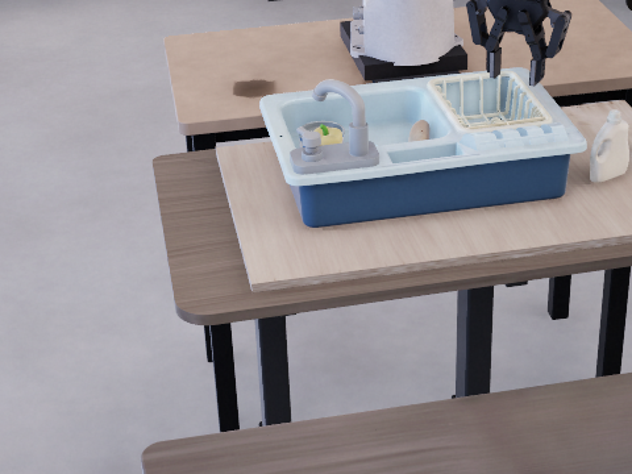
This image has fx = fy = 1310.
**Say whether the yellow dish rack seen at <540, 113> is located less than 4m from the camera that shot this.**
yes

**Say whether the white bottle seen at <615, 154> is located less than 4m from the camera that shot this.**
yes

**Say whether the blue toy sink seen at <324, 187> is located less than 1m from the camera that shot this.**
no

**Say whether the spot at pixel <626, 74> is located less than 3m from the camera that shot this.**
yes

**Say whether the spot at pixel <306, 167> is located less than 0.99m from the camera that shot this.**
no

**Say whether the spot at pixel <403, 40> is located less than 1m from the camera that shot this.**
no

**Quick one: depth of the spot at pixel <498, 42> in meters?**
1.72m

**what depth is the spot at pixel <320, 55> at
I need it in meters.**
2.23m

